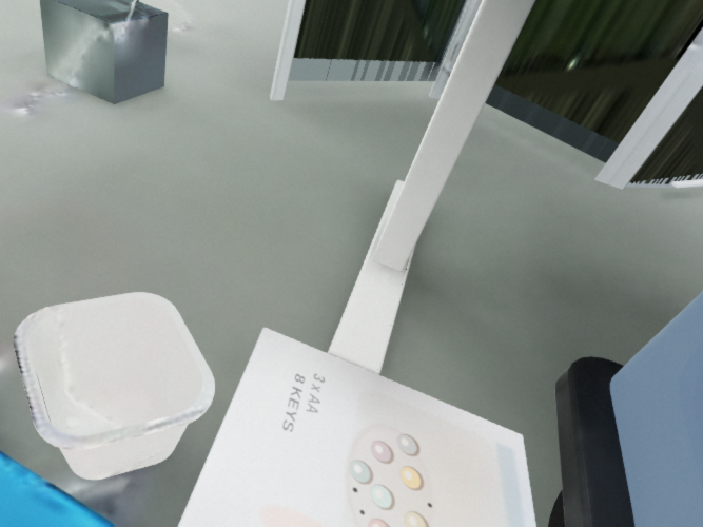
Estimate how far the white container near [101, 369] lies from the spot at [19, 360] in the physical scene.

0.119 metres

The white container near [101, 369] and the spot at [494, 504]: which one is nearer to the camera?

the spot at [494, 504]

Estimate the distance from the camera to the dark box near [77, 56].

0.963 metres

Estimate how far from the lens the spot at [432, 4] is.

1.326 metres

What is the distance between the camera and the spot at [300, 498]?

0.339 metres

Can you tell me which is farther away, the spot at [426, 11] or the spot at [100, 362]?

the spot at [426, 11]

please estimate depth for the spot at [19, 360]

0.401 metres

